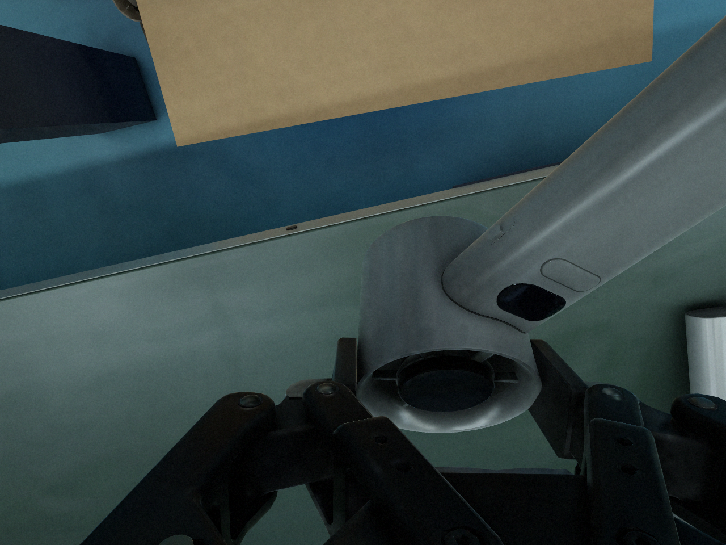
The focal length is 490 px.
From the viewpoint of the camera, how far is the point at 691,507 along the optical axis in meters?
0.11

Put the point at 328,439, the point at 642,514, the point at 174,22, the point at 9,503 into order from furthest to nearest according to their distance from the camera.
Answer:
the point at 174,22 > the point at 9,503 > the point at 328,439 > the point at 642,514

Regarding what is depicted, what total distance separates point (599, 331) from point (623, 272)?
0.129ft

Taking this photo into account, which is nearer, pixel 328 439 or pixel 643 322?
pixel 328 439

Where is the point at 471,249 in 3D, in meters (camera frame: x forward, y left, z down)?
(0.140, -0.031, -0.007)

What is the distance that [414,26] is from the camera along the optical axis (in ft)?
1.78

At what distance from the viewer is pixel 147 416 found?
12.56 inches

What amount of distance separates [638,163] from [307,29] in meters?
0.51

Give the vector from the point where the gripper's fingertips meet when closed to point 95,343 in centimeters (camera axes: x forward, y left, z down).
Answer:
(13.3, 19.2, 1.4)

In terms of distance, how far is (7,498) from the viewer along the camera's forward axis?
0.33 meters

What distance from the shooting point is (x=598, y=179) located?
4.28 inches

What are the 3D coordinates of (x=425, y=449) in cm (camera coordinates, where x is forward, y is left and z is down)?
(33.1, -4.2, 11.9)

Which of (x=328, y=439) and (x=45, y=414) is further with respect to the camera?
(x=45, y=414)

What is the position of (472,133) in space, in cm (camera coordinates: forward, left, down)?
(97.6, -21.8, -27.6)

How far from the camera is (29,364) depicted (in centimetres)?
30.7

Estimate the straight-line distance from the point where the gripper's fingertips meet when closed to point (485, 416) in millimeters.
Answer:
25

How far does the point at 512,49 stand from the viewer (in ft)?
1.81

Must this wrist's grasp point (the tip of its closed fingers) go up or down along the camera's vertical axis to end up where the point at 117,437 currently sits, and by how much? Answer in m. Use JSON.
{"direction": "down", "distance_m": 0.078}

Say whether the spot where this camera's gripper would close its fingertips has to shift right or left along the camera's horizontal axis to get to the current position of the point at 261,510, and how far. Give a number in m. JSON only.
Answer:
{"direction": "left", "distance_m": 0.049}

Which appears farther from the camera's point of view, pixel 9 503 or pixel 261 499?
pixel 9 503

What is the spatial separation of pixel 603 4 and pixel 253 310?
0.52 meters

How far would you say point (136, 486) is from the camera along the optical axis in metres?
0.09

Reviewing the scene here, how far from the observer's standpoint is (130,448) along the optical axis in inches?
12.81

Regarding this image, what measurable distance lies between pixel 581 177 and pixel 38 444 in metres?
0.36

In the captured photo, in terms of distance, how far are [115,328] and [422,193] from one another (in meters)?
0.79

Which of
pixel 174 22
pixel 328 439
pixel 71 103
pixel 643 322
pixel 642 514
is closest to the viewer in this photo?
pixel 642 514

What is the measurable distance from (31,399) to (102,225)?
2.584 feet
